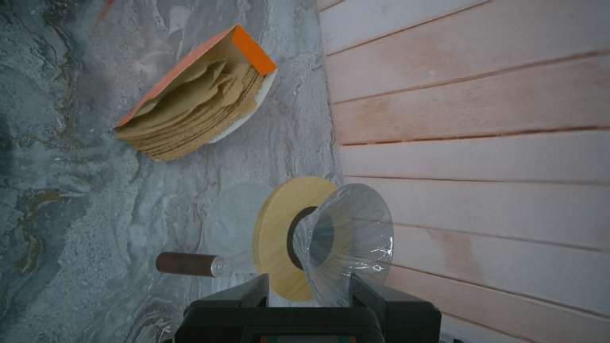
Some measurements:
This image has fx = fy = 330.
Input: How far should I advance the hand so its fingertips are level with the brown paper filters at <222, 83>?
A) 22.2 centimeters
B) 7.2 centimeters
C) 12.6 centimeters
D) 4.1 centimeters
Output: C
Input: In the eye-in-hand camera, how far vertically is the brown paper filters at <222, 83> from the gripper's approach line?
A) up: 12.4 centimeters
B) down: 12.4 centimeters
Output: A
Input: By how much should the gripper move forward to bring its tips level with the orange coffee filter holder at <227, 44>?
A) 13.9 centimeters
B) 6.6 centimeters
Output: A
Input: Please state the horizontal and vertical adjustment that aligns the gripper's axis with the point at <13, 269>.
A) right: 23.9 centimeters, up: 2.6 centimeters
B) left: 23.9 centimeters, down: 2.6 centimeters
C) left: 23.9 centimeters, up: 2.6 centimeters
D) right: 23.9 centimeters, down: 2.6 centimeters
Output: B
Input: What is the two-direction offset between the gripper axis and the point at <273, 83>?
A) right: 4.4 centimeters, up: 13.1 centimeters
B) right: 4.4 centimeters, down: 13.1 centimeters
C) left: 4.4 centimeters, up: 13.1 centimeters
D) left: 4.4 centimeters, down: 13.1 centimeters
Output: C
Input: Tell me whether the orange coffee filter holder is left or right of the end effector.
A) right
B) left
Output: B
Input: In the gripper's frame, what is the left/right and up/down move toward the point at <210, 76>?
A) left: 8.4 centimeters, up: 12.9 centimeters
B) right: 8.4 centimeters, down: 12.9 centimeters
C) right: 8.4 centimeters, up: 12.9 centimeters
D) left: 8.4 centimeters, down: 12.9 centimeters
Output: A
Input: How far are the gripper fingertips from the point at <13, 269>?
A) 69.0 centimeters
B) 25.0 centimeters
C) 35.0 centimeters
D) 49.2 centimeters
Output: B
